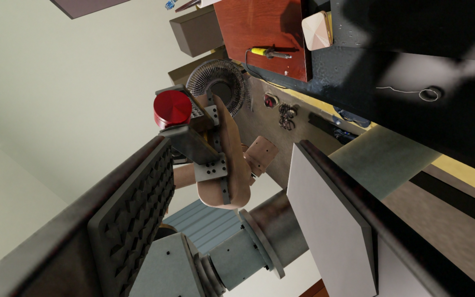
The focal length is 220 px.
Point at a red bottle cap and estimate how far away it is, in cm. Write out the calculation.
Position in the image: (166, 112)
Opposite edges: (153, 112), (191, 104)
Apparent span = sqrt((191 - 153)^2 + (112 - 104)^2) = 39 px
Actual span: about 3.0 cm
Depth = focal length * actual span / apparent span = 220 * 3.0 / 39 = 16.9 cm
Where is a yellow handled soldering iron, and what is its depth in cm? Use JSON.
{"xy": [269, 54], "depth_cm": 53.3}
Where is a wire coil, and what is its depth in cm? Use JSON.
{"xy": [436, 90], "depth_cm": 28.9}
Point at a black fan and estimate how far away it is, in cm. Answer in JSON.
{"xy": [225, 86], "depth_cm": 122.6}
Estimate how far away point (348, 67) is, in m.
0.40
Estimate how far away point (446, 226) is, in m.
1.21
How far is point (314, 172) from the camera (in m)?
0.06
